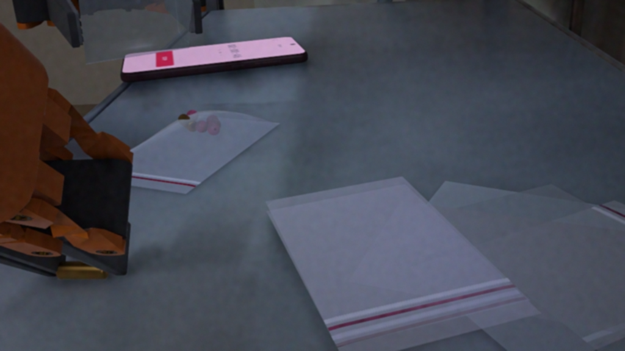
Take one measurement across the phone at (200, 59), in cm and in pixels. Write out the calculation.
True size: about 15.6 cm
Edges: (120, 69), (303, 48)
Size in pixels = sqrt((303 - 120)^2 + (69 - 48)^2) = 184 px
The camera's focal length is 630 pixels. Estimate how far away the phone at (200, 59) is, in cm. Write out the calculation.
Distance = focal length * true size / size in pixels = 630 * 15.6 / 184 = 53.4 cm
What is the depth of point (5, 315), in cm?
23.3
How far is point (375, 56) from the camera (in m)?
0.555
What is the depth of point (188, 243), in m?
0.274
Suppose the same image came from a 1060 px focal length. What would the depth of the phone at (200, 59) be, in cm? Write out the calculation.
Distance = focal length * true size / size in pixels = 1060 * 15.6 / 184 = 89.9 cm
